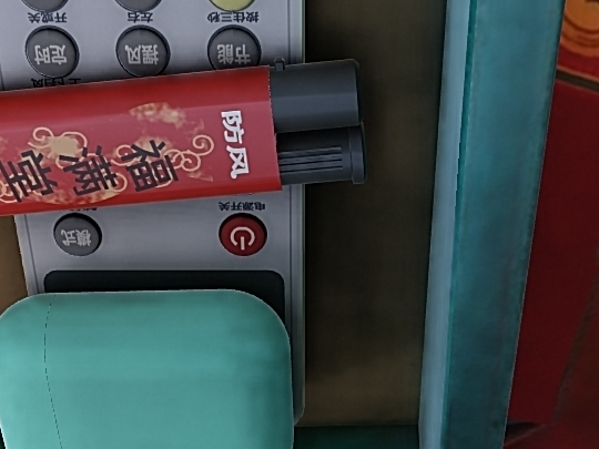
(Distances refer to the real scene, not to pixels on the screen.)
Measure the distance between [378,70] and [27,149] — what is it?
65mm

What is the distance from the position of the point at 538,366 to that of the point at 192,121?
0.103 m

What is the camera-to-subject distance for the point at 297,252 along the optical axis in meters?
0.176

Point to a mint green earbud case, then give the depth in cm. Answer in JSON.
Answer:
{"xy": [200, 376], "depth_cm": 16.3}

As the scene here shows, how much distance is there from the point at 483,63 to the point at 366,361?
9.9 centimetres

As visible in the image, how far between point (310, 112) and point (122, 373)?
0.056 metres

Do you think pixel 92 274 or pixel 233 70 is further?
pixel 92 274

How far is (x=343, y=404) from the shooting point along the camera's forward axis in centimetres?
21.2

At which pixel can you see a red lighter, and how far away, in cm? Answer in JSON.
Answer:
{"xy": [27, 139], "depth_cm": 15.4}

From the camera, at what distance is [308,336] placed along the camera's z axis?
0.204 m

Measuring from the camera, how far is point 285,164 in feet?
0.513

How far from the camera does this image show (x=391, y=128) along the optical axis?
181 millimetres

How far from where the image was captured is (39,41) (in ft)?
0.513

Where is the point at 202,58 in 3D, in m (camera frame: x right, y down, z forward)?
(-0.016, -0.028, 0.159)

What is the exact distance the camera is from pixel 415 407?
212mm

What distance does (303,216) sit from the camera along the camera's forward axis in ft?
0.569

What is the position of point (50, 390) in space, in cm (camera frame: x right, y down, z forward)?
(-4.4, 2.9, 16.5)

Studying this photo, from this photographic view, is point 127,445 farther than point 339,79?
Yes
